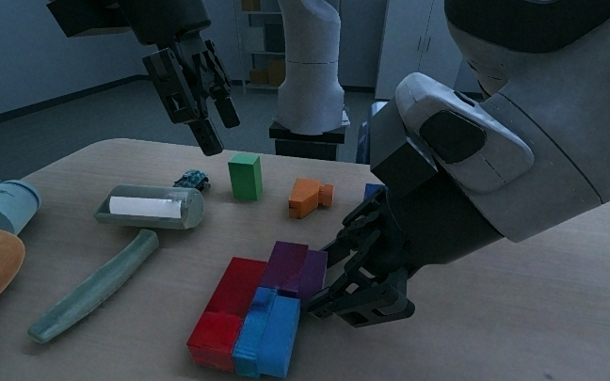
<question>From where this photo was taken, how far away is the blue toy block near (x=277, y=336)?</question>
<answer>roughly 8.5 inches</answer>
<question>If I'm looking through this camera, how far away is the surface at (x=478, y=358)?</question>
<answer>roughly 9.2 inches</answer>
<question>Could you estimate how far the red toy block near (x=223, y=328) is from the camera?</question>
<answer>roughly 8.7 inches</answer>
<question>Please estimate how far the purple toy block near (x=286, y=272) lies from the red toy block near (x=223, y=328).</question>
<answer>roughly 2.9 inches</answer>
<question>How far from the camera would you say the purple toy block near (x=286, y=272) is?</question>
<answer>roughly 10.6 inches</answer>
